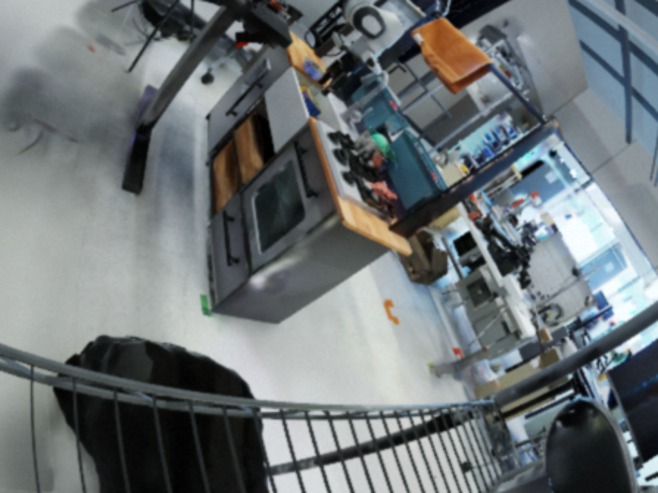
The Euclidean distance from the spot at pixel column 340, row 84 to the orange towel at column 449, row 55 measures 0.359 m.
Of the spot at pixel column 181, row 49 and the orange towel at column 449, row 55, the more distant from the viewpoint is the spot at pixel column 181, row 49.
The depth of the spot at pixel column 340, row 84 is 1.087 m.
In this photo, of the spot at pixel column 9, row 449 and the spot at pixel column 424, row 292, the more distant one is the spot at pixel column 424, row 292.
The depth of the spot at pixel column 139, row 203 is 1.126 m.
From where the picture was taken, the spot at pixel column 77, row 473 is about 0.577 m away.
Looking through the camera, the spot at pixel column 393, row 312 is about 2.020 m away.
